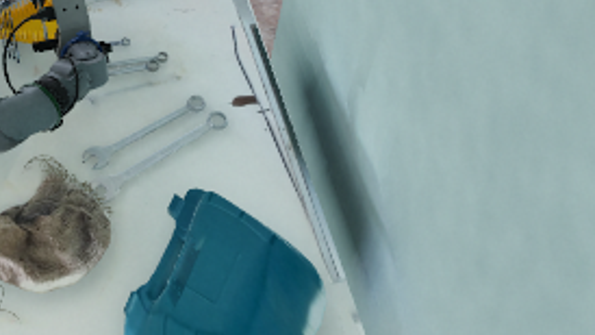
Prompt: Find the distance between the teal plastic tool case at (218, 320) and the camera. Answer in cm.
Response: Looks like 151 centimetres.

Prompt: What is the depth value of the brown burlap rag at (68, 251), in cm?
Response: Roughly 160 centimetres.

Prompt: camera to the spot at (237, 251) distance pls
Answer in cm.
Response: The depth is 158 centimetres.

Prompt: Compute the depth difference, the spot at (18, 7) minus the spot at (294, 307). Answer in cm.
Response: The spot at (18, 7) is farther by 29 centimetres.

Prompt: Estimate the camera's range to the wrench at (109, 181). Answer in cm.
Response: I'd say 171 centimetres.

